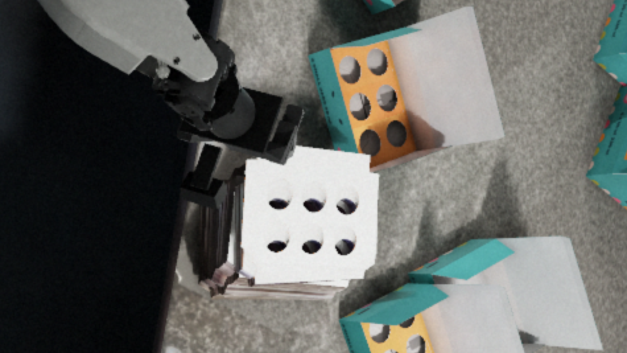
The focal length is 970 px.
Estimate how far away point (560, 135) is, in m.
1.78
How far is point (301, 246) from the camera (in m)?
1.40
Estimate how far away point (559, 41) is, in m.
1.77
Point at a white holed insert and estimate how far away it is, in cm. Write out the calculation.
Position in the image: (321, 167)
Opposite edges: (306, 264), (313, 148)
Span in pixels = √((313 − 306)² + (264 − 148)²) = 116 px
Real span ≈ 16.1 cm
Depth = focal length × real span / span in pixels = 970 × 16.1 / 116 = 134.6 cm
